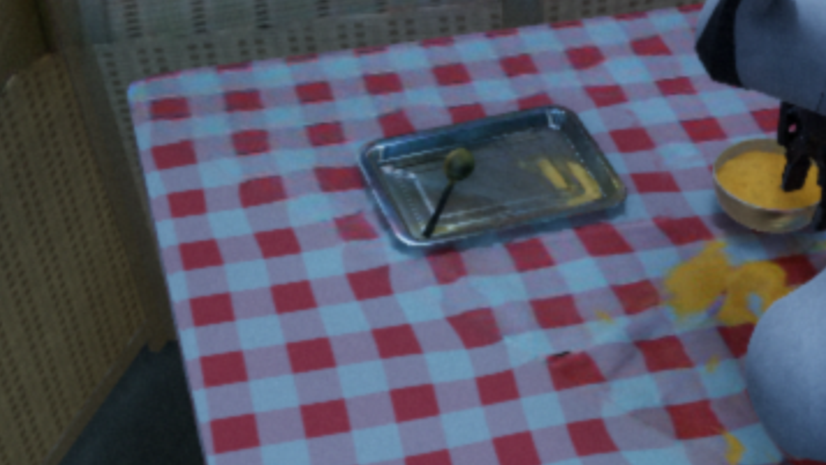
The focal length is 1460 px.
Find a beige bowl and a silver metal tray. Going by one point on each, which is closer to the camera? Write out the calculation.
Beige bowl: pixel (748, 211), depth ≈ 144.5 cm
Silver metal tray: pixel (517, 160), depth ≈ 160.6 cm
Compare the depths: 144.5 < 160.6
Answer: beige bowl
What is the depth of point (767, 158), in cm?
151.5
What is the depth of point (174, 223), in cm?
156.7
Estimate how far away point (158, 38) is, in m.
2.067
